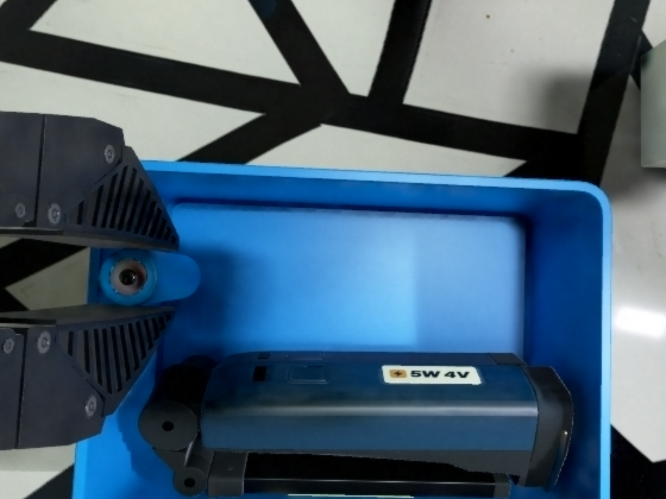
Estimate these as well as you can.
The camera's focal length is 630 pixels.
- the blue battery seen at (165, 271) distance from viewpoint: 212 mm
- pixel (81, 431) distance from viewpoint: 155 mm
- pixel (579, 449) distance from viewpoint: 241 mm
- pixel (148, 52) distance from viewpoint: 315 mm
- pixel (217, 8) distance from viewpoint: 316 mm
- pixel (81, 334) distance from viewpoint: 155 mm
